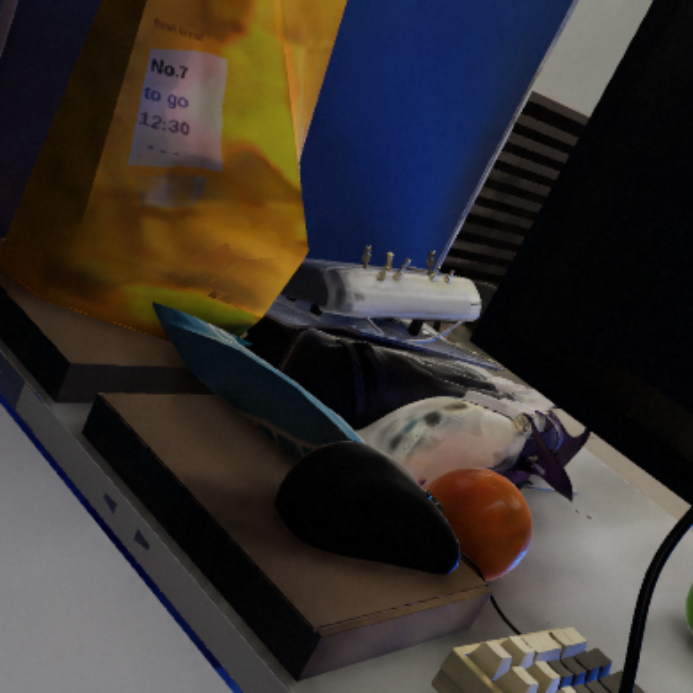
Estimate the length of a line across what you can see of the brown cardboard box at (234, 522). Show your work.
Physical size ≈ 24.3 cm
Edges: (86, 421), (414, 644)
Apparent size = √((414 − 86)² + (644 − 421)²) = 397 px
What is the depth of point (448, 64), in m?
1.00
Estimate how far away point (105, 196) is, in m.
0.68
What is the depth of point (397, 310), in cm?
91.7
